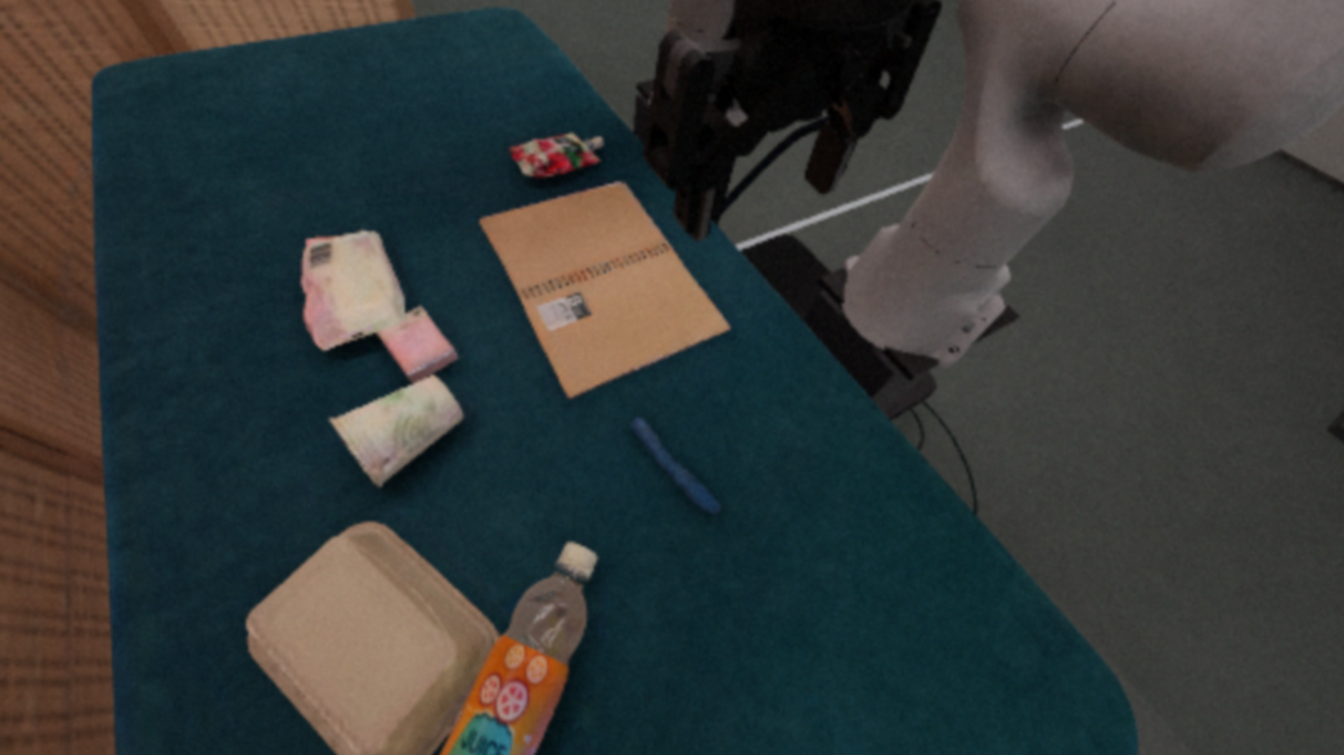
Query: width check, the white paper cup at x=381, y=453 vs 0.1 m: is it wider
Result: Nope.
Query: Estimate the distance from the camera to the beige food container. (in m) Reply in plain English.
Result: Somewhere near 0.346 m.
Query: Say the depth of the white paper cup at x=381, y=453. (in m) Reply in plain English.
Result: 0.425 m or so.
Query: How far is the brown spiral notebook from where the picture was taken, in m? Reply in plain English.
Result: Close to 0.647 m.
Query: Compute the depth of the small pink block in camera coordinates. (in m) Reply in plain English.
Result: That's 0.535 m.
